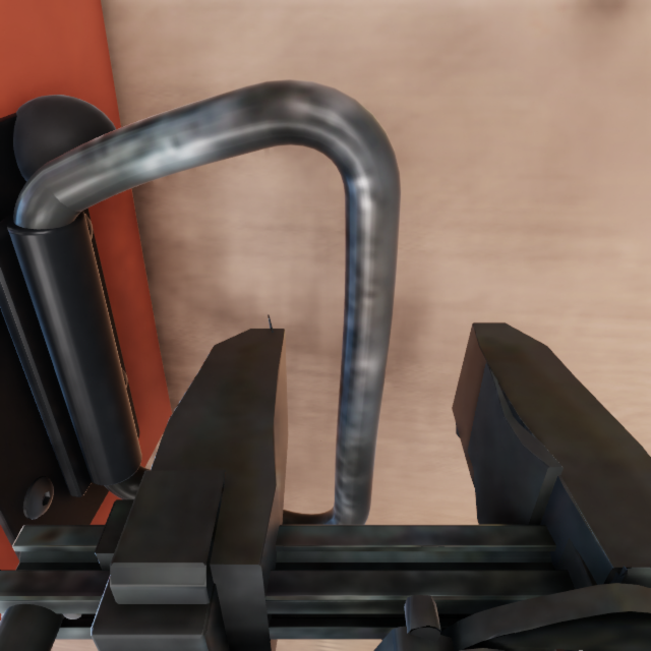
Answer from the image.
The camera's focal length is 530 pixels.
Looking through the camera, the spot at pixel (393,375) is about 0.15 m away.
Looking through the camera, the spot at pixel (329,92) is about 0.07 m away.
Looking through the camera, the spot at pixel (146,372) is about 0.14 m away.
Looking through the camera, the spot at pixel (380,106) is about 0.11 m away.
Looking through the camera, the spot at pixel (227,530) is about 0.06 m away.
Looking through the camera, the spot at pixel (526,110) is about 0.10 m away.
